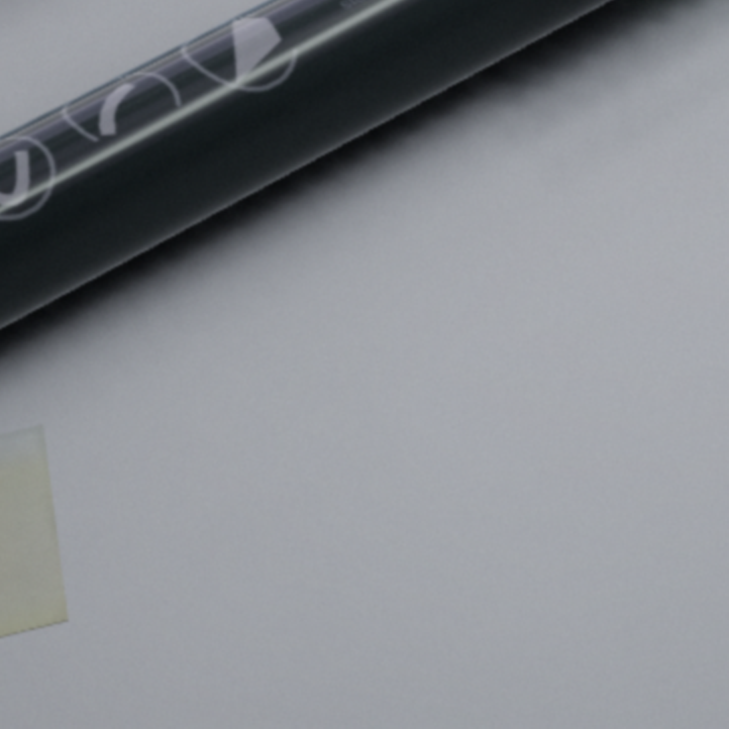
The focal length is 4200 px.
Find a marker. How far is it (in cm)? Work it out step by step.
Pixel: (170, 112)
Opposite edges: (194, 36), (270, 183)
Apparent span = sqrt((270 - 194)**2 + (183 - 36)**2) = 165 px
Real span ~ 1.6 cm
Distance from the camera = focal length * real span / apparent span = 4200 * 1.6 / 165 = 40.7 cm
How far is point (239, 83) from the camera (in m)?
0.399
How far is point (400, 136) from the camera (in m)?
0.416
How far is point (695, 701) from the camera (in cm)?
34.5
